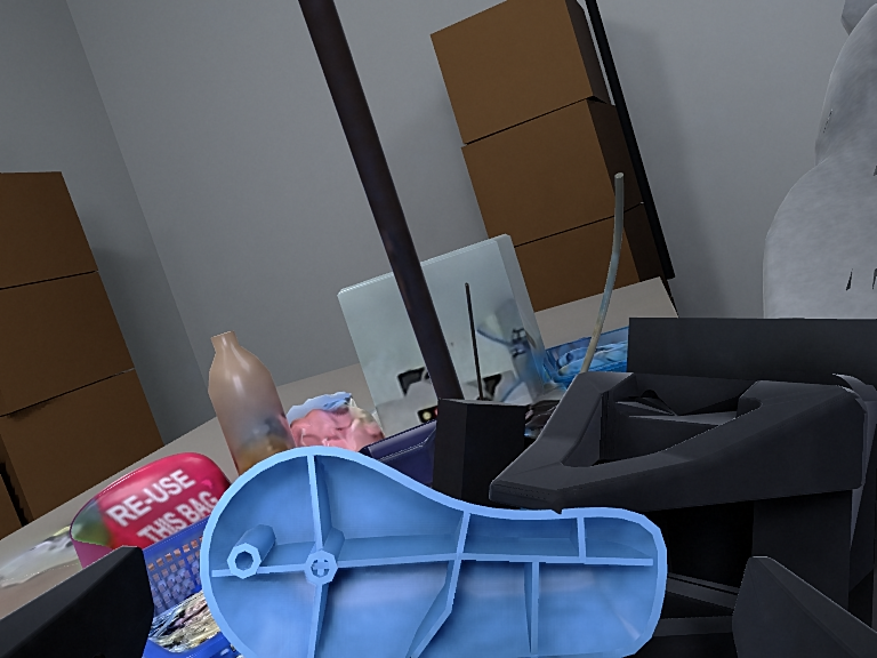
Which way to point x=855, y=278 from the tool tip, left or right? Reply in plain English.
For alignment with point x=855, y=278, the direction of travel is right.
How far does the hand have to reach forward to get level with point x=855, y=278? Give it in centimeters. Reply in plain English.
For the fingertips to be even with point x=855, y=278, the arm must advance 19.8 centimetres.
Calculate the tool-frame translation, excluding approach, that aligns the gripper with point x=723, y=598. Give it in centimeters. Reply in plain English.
Aligning the claw with point x=723, y=598 in the gripper frame takes 6.2 centimetres to the right and 4.5 centimetres down.
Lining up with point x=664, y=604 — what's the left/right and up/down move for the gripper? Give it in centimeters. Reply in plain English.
For the TCP to aim directly at point x=664, y=604, the required in-plane correction is 4.8 centimetres to the right and 4.6 centimetres down.
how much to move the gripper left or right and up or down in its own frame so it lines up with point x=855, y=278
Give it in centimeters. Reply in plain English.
The in-plane displacement from the gripper axis to point x=855, y=278 amounts to 15.6 centimetres to the right and 3.1 centimetres down.
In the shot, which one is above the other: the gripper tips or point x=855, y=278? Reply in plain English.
Point x=855, y=278 appears above the gripper tips in the shot.
